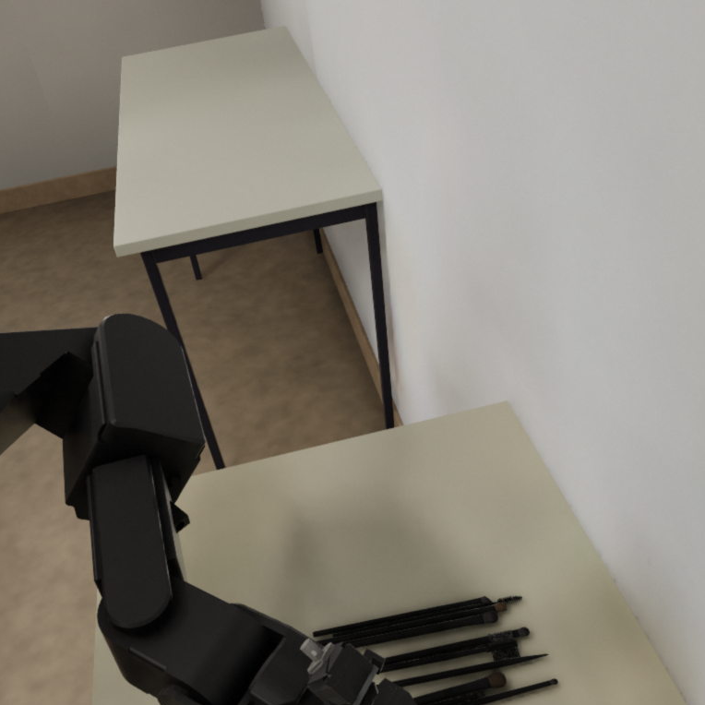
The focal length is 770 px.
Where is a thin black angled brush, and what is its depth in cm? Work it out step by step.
Position in the image: (471, 603)
Opposite edges: (312, 634), (489, 598)
Size in the image = sqrt((489 - 312)**2 + (634 - 598)**2) = 181 px
True size ~ 17.4 cm
Depth = focal length * true size / size in the image = 770 * 17.4 / 181 = 74.0 cm
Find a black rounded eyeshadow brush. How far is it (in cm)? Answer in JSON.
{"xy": [393, 636], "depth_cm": 72.2}
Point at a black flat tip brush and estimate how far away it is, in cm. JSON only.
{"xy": [456, 615], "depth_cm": 73.1}
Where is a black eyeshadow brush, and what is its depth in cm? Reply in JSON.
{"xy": [402, 657], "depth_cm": 70.5}
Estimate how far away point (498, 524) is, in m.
0.815
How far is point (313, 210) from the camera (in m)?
1.444
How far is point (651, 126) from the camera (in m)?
0.503
